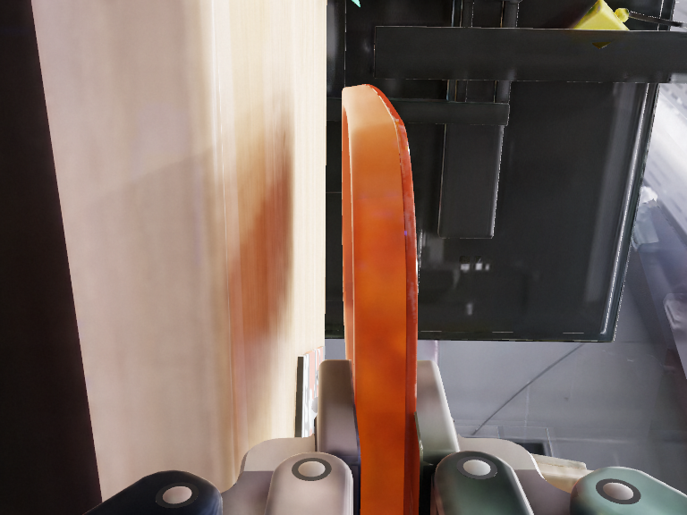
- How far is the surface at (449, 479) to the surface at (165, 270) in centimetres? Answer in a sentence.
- That's roughly 8.5 cm.
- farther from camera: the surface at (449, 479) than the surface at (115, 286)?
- no
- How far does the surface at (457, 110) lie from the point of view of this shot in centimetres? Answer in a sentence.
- I'd estimate 148.8 cm.
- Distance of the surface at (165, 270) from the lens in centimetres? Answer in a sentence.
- It's roughly 15.3 cm from the lens.
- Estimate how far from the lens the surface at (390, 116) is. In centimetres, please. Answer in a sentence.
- It's about 14.3 cm away.
